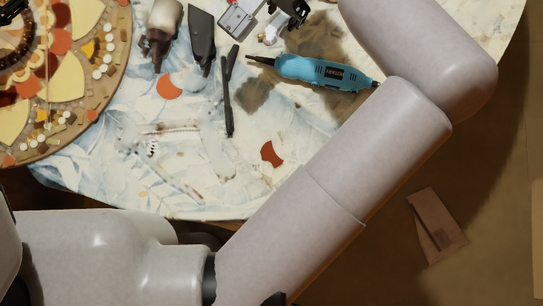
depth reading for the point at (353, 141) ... 0.540m
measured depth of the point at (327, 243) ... 0.543m
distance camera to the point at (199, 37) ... 1.043m
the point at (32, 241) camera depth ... 0.542m
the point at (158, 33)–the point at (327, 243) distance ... 0.633m
